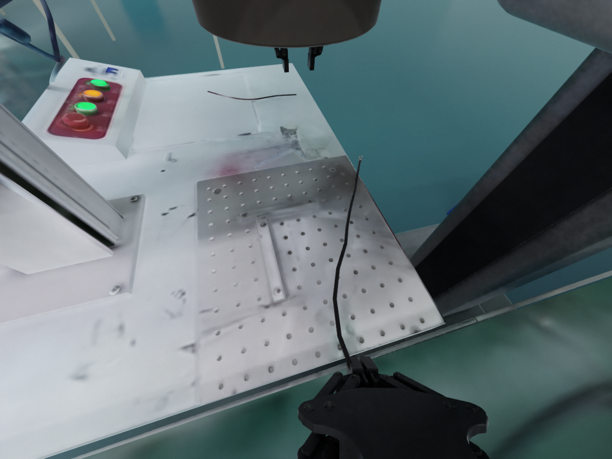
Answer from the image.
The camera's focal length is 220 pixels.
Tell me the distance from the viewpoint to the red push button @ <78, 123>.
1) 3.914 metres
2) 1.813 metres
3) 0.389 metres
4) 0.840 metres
3) 0.389 metres

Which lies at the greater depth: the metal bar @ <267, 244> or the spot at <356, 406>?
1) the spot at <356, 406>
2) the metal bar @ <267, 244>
2) the metal bar @ <267, 244>

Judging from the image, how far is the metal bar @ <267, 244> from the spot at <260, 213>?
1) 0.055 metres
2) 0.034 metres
1) 0.055 metres

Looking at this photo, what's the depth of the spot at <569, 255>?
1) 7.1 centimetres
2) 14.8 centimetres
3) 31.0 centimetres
3) 31.0 centimetres

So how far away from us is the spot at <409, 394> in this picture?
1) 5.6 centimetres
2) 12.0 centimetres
2) 12.0 centimetres

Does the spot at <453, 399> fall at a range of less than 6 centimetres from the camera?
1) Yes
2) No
2) No

